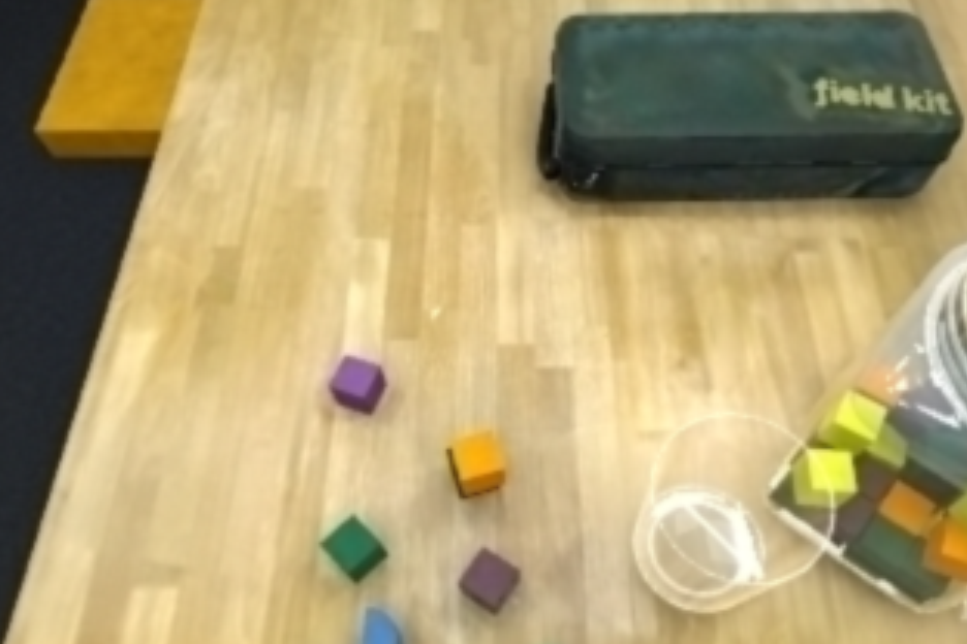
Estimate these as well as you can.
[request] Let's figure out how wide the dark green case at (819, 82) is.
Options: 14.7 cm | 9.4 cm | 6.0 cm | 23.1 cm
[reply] 14.7 cm
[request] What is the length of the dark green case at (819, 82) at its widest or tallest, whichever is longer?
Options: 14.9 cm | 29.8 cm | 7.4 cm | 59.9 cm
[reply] 29.8 cm
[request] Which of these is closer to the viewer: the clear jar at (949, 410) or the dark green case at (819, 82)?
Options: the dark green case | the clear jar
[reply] the clear jar
